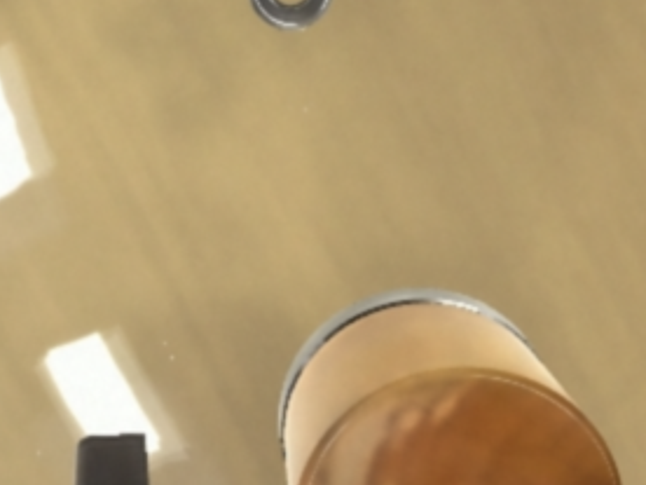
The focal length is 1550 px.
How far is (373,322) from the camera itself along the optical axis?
0.188m

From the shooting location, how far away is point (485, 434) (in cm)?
16.8

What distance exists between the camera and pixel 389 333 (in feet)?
0.597

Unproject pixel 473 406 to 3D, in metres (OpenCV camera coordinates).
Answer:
(0.016, 0.017, 0.167)

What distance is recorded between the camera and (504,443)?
0.168m

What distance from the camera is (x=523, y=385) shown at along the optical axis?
168 millimetres

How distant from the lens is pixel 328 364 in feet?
0.605

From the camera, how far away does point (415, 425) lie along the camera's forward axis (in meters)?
0.167

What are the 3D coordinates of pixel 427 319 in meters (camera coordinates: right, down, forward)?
(0.012, 0.009, 0.185)

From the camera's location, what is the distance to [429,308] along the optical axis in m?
0.190

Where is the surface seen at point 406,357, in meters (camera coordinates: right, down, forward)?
(0.009, 0.012, 0.173)

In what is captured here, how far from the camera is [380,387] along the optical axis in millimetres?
167
